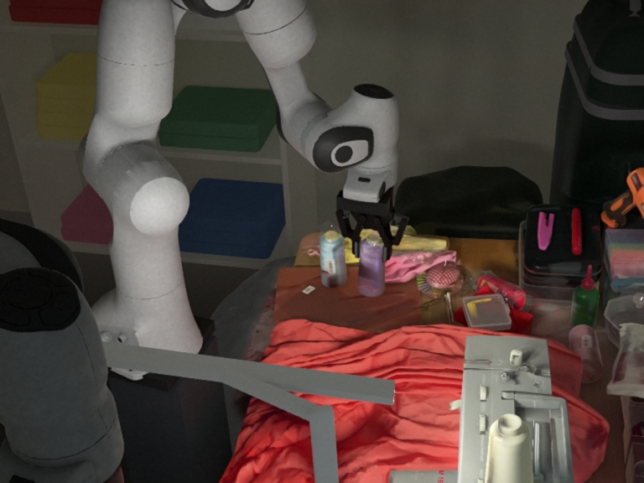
### Tell me how far into the scene the purple cylinder at [369, 245] sits, measured from the camera. Reply in plain English.
From where the picture was taken, the purple cylinder at [369, 245] is about 1.72 meters away.

### Compute the depth difference, the red checked pincushion at [452, 278] minus the spot at pixel [426, 444]. Reply in plain English.
With the spot at pixel [426, 444] set to zero depth, the red checked pincushion at [452, 278] sits at 0.47 meters.

### How far away from the viewer does the spot at pixel [482, 331] sit? Reply in plain English.
The spot at pixel [482, 331] lies at roughly 1.64 meters from the camera.

